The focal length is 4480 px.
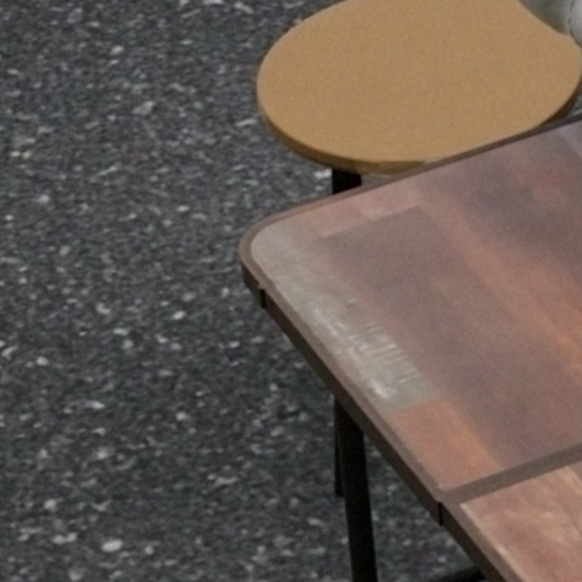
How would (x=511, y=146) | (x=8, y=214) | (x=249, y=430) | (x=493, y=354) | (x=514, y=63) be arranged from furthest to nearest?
1. (x=8, y=214)
2. (x=249, y=430)
3. (x=514, y=63)
4. (x=511, y=146)
5. (x=493, y=354)

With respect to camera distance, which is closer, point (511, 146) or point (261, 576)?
point (511, 146)

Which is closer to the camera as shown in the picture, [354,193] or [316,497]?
[354,193]

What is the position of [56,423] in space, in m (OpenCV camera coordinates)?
(-0.253, 0.142, 4.822)

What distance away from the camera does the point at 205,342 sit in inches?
193.51

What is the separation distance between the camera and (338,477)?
15.250 feet

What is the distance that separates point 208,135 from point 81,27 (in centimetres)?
31.4

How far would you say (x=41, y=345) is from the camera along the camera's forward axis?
494.3 cm

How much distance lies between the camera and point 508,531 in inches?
137.05

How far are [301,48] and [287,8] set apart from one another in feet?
3.053

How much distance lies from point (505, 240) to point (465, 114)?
624 mm

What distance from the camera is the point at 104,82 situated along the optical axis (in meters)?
5.378

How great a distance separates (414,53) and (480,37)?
70mm

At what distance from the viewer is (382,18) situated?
15.033 feet

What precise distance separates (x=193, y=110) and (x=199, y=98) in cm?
2.6

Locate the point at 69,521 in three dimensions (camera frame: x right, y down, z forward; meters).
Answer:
(-0.231, 0.240, 4.678)

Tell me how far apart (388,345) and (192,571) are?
3.080ft

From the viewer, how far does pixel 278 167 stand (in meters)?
5.187

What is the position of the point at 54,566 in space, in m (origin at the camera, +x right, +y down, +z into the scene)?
(-0.243, 0.284, 4.618)

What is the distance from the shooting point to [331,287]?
3.777m

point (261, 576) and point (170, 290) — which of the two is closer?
point (261, 576)

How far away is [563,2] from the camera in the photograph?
12.444 feet

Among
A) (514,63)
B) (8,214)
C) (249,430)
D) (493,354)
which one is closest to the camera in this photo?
(493,354)
